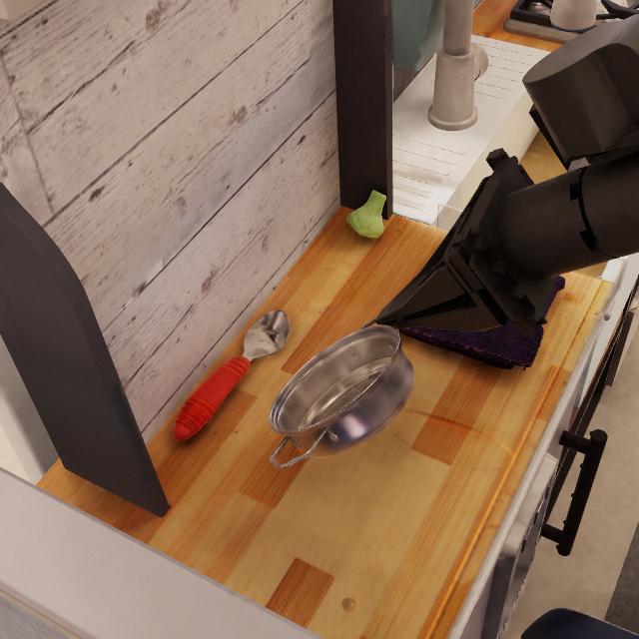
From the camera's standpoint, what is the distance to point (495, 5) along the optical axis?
1021mm

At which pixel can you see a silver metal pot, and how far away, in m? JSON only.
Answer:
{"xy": [327, 402], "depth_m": 0.585}

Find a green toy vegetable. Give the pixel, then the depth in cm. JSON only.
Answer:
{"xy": [370, 220], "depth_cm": 73.2}

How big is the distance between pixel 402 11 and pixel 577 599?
2.376ft

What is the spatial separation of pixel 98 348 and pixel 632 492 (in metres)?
0.913

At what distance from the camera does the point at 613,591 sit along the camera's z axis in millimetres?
1073

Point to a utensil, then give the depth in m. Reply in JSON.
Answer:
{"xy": [196, 409], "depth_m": 0.610}

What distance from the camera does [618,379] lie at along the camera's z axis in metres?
1.300

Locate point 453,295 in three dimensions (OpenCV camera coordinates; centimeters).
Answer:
(8.2, -1.5, 52.9)

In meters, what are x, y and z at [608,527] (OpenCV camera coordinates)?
(0.377, 0.272, 1.133)

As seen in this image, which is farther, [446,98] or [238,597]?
[446,98]

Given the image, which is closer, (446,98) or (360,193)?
(360,193)

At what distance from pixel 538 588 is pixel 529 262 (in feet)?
2.269

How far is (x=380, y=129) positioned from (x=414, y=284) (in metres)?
0.180

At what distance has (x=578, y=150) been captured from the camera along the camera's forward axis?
1.506 feet

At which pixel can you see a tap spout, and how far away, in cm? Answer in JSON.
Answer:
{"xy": [461, 14], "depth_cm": 77.7}

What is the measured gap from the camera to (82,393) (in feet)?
1.642

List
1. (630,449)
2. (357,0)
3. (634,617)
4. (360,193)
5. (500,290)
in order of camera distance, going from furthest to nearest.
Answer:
(630,449) → (634,617) → (360,193) → (357,0) → (500,290)

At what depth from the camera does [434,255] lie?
57.3 centimetres

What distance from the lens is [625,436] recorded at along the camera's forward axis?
122.9 centimetres

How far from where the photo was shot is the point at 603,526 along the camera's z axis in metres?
1.134
